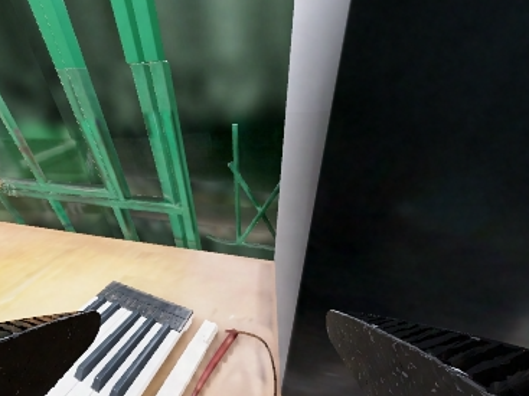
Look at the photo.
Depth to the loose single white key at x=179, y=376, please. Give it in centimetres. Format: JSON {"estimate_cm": 26.3}
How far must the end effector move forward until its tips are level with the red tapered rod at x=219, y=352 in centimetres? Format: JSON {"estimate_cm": 18.0}
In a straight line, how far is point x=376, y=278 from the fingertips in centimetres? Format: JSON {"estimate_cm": 10.0}
